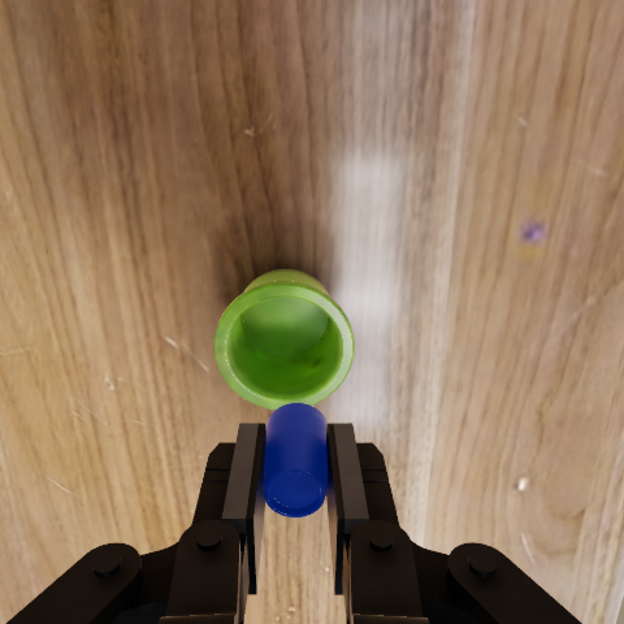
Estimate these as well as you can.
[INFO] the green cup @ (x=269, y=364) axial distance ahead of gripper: 8.8 cm
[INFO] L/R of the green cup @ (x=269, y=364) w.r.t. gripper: left
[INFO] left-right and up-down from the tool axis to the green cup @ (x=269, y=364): left: 1.1 cm / down: 1.8 cm
